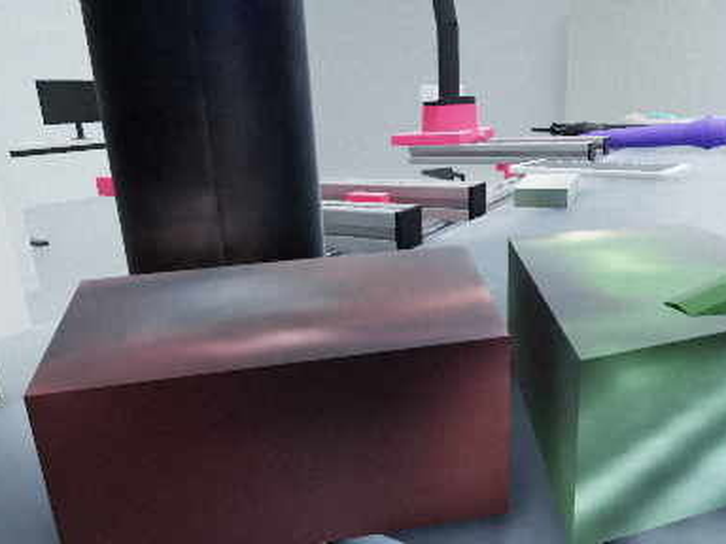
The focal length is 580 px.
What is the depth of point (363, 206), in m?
0.399
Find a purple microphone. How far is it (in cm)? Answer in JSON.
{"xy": [725, 131], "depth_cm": 82.0}
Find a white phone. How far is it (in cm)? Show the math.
Position in the image: (639, 169)
Edge pixels: (514, 165), (686, 173)
Size in pixels = √((686 − 514)² + (173 − 165)²) = 172 px
Physical size ≈ 19.3 cm
Depth = focal length × physical size / size in pixels = 580 × 19.3 / 172 = 65.1 cm
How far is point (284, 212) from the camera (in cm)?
20.1
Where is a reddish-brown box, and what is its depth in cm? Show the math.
Position in the image: (273, 384)
Edge pixels: (30, 427), (510, 382)
Size in pixels = √((510 − 30)² + (427 − 382)²) = 482 px
Physical size ≈ 9.1 cm
Depth = focal length × physical size / size in pixels = 580 × 9.1 / 482 = 11.0 cm
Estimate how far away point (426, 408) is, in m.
0.118
